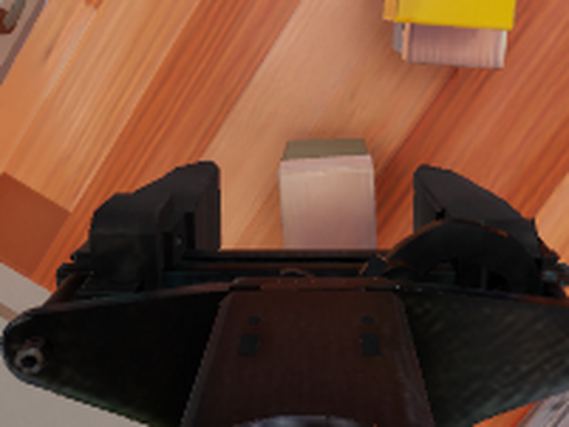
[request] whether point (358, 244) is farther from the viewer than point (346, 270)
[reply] yes
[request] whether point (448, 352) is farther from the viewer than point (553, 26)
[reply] no
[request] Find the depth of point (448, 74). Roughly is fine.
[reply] 21 centimeters
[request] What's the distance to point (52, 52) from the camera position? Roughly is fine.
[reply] 22 centimeters
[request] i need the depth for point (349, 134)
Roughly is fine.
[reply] 22 centimeters
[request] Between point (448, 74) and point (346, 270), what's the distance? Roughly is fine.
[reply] 12 centimeters
